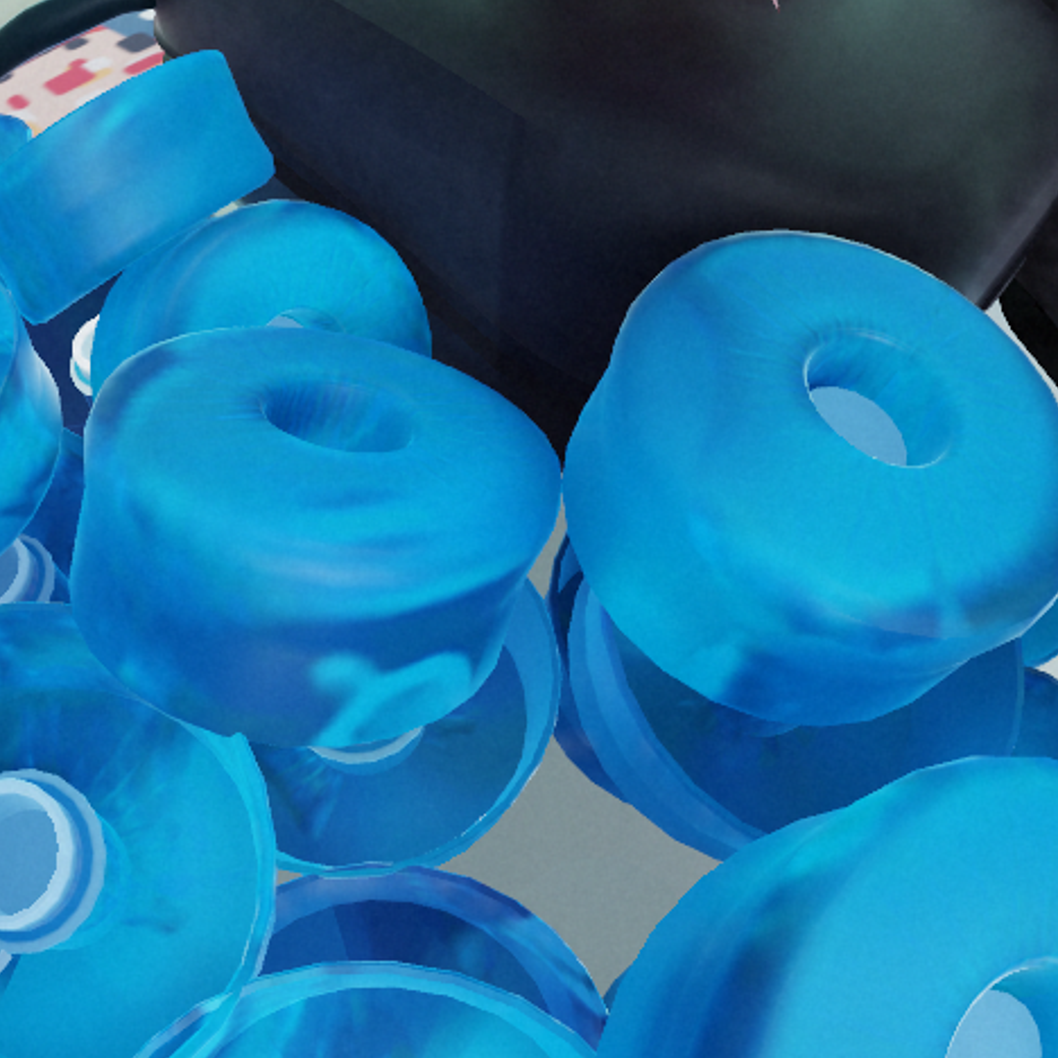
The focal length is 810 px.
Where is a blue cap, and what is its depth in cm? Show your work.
Pixel: (290, 469)
Edges: (79, 515), (535, 562)
Size in the image = √((535 − 79)² + (562 − 515)²) = 458 px
Physical size ≈ 4.7 cm
Distance = focal length × physical size ÷ size in the image = 810 × 4.7 ÷ 458 = 8.3 cm
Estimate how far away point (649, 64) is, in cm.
9.8
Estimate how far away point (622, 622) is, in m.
0.084
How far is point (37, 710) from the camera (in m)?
0.104
